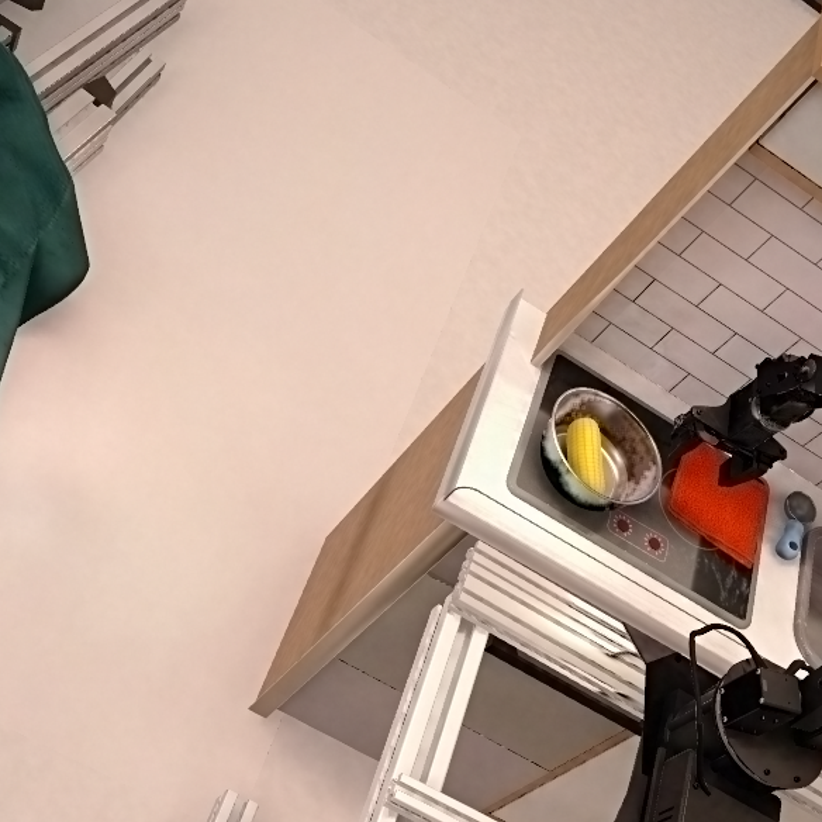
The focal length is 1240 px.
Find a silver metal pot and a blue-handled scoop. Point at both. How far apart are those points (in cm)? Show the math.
Silver metal pot: pixel (621, 470), depth ~ 118.0 cm
Blue-handled scoop: pixel (794, 511), depth ~ 128.8 cm
Difference in the image plane ~ 19.8 cm
Depth difference = 128.8 - 118.0 = 10.8 cm
Straight-line distance = sqrt(difference in the image plane**2 + depth difference**2) = sqrt(19.8**2 + 10.8**2) = 22.6 cm
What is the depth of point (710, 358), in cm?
123.6
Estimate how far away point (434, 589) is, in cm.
118.4
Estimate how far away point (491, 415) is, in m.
1.145
